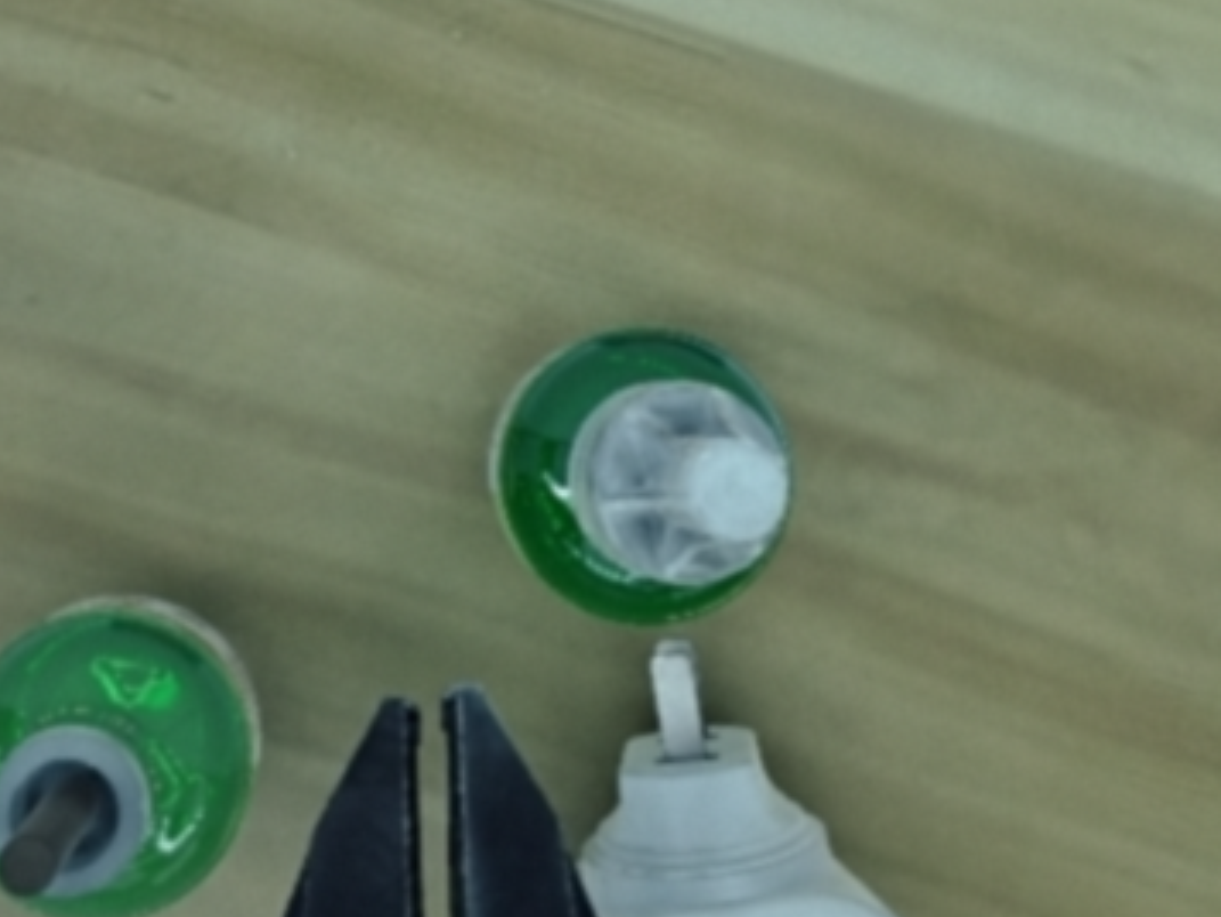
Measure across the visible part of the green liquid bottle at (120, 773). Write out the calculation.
True span ≈ 4.5 cm
Edges: (0, 653), (215, 868)
Span in pixels = √((215 − 0)² + (868 − 653)²) = 304 px
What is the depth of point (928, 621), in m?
0.25
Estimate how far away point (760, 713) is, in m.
0.25
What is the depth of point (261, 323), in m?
0.26
